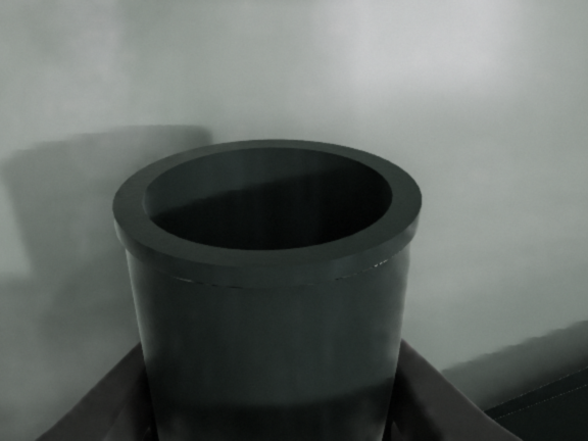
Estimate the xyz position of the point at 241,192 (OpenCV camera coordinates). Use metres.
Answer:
(-0.008, -0.004, 0.106)

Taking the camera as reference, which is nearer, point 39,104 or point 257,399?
point 257,399

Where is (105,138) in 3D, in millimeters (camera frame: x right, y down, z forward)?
(-38, -17, 138)

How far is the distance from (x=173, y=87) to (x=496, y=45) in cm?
7.1

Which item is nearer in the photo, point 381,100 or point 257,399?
point 257,399

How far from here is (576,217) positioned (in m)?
0.166

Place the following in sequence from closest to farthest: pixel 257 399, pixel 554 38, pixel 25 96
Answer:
pixel 257 399 < pixel 25 96 < pixel 554 38

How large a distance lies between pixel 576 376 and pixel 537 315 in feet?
0.059

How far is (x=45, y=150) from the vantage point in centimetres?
13.6

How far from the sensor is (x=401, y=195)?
8.7 centimetres

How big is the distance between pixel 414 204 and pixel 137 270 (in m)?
0.035

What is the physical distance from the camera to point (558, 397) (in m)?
0.151

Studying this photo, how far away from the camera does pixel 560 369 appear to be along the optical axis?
17.7 centimetres

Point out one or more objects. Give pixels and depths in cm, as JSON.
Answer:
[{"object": "black floor nozzle", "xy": [221, 283], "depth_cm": 7.3}]

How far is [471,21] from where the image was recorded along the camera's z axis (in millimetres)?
148

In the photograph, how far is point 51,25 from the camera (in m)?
0.131

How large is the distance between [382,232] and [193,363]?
2.7 cm

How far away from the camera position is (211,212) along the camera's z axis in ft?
0.344
